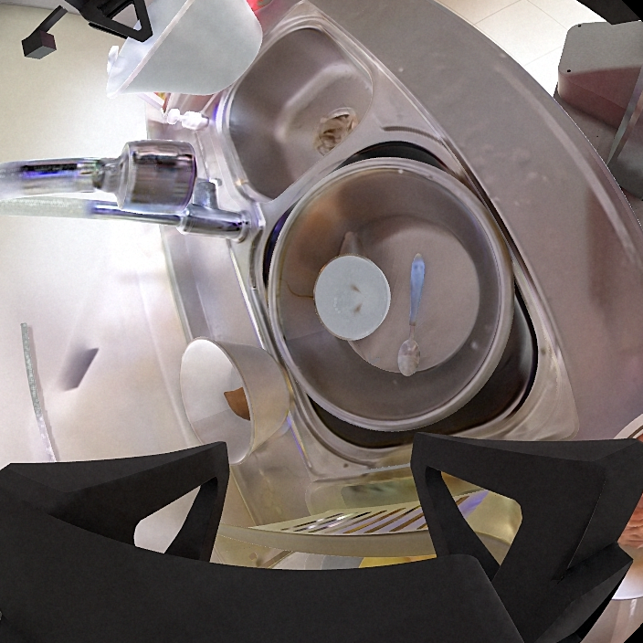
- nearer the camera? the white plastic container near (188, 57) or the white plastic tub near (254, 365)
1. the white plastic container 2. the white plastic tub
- 1
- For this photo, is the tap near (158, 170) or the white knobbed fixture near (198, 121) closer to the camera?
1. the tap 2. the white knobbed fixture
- 1
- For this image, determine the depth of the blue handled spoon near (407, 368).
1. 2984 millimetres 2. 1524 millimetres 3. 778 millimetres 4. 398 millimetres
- 4
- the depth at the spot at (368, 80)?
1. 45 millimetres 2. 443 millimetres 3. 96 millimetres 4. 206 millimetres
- 2
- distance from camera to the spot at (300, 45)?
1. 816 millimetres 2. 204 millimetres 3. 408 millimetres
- 3
